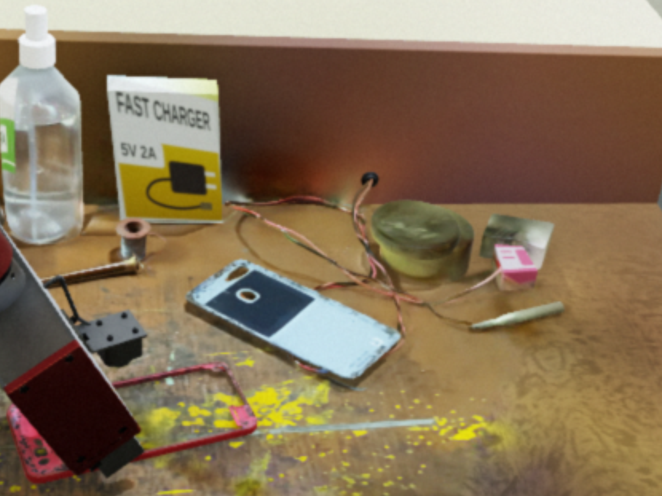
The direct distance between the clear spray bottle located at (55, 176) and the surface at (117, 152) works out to 54 mm.
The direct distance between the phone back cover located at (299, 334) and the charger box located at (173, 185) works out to 184 mm.
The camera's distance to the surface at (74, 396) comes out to 667 mm.
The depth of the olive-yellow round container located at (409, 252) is 991 mm.
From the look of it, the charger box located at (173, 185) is 1034 mm from the camera.
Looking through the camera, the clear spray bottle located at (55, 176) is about 979 mm away.
